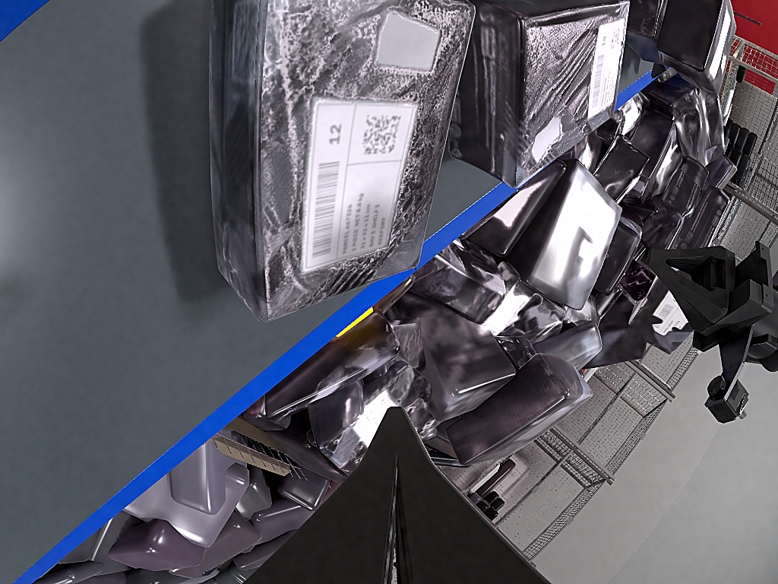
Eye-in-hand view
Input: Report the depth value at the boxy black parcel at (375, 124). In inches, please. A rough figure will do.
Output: 11
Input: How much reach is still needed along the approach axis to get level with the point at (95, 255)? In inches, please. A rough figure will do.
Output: 7
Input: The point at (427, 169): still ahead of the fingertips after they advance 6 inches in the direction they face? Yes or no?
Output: yes
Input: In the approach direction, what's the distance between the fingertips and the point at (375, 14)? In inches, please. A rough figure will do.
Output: 8
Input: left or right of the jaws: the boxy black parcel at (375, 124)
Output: left
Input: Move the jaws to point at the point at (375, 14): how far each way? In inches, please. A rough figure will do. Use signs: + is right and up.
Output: -1, +6
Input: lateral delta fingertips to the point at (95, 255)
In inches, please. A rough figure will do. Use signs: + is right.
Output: -11
